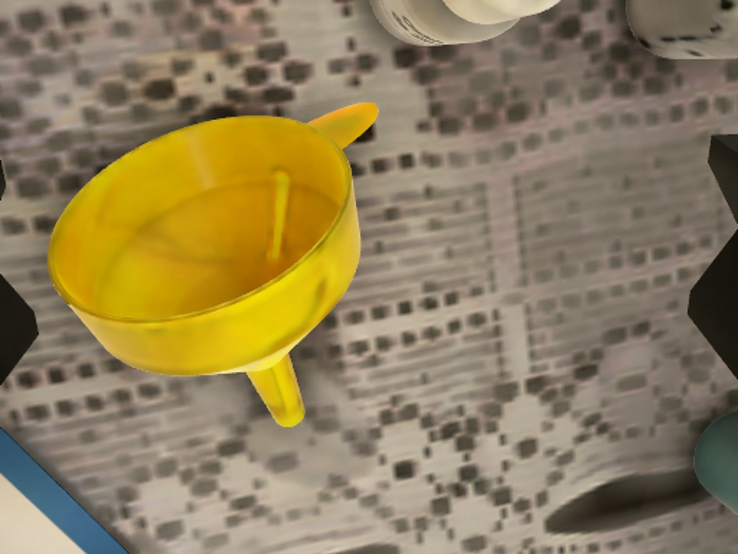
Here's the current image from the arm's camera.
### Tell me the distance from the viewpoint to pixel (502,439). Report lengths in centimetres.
about 19.8cm

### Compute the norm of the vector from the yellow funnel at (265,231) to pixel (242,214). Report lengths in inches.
about 0.2in

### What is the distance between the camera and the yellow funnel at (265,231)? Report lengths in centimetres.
about 16.8cm

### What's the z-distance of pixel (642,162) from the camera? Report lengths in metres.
about 0.188m

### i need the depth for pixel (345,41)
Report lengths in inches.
about 6.7in

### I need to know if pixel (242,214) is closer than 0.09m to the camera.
no

